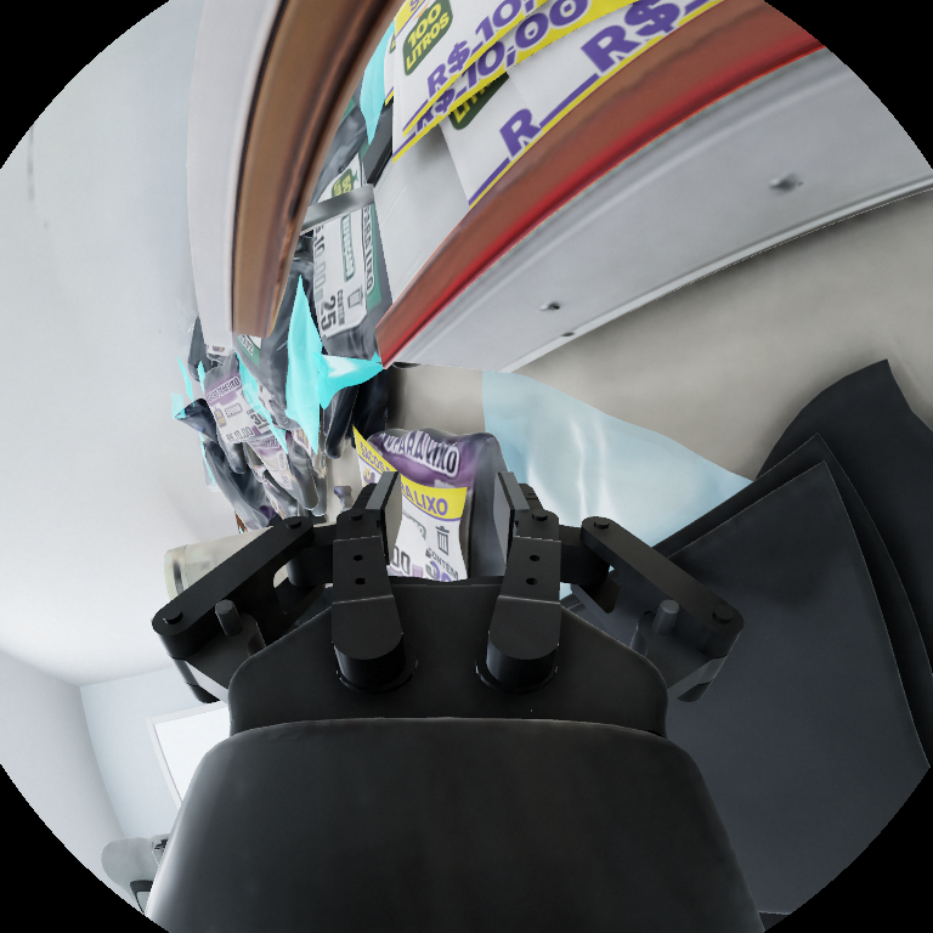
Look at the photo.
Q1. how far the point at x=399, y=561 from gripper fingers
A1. 106 mm

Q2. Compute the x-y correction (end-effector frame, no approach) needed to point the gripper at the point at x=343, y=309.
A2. left by 76 mm and up by 85 mm

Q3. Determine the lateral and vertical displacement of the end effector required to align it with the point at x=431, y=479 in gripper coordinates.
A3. left by 10 mm and down by 14 mm

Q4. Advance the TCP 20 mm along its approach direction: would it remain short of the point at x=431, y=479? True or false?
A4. true

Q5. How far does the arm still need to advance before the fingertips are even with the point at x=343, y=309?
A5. 137 mm

